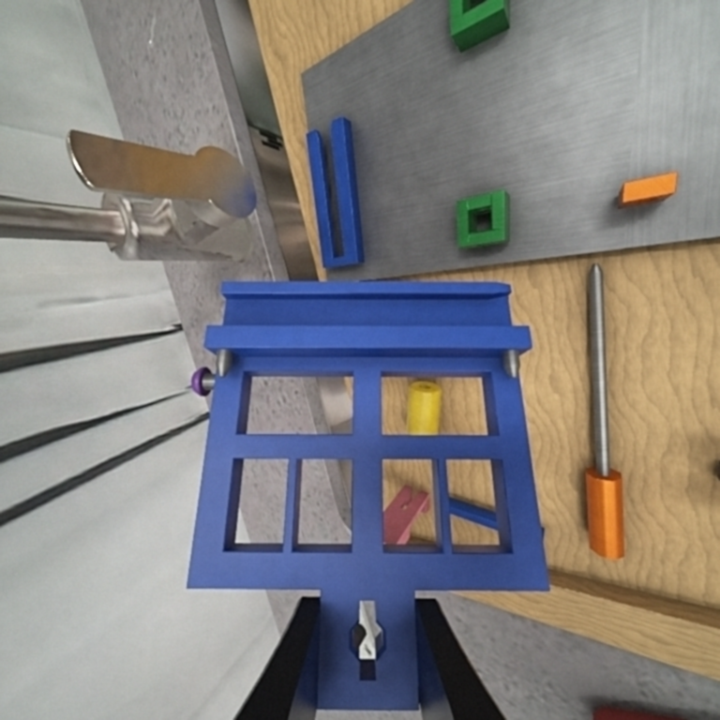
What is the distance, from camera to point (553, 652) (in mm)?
223

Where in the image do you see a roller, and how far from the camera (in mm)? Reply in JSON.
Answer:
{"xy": [422, 408], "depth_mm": 217}

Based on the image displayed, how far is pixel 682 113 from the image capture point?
0.13 m

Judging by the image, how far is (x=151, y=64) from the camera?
1.005 ft

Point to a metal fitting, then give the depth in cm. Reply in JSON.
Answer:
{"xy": [212, 198], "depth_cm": 18.9}

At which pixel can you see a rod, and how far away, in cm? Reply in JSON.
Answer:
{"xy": [606, 527], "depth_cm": 17.6}

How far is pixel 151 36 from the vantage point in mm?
297

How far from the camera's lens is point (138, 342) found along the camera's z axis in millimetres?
357

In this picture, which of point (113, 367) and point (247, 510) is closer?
point (113, 367)

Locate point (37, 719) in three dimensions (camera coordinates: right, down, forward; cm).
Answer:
(-27.2, 30.3, 26.8)

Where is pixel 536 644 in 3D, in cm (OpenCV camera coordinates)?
(12.8, 20.6, 22.9)

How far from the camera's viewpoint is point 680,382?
0.16 m

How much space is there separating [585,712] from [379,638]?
25.5 centimetres

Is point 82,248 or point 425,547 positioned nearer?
point 425,547

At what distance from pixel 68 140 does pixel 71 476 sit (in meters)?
0.30

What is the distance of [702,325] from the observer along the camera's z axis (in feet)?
0.48

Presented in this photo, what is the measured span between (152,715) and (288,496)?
444mm

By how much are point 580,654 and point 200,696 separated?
0.42m

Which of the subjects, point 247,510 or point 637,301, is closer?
point 637,301

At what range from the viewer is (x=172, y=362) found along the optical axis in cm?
38.3
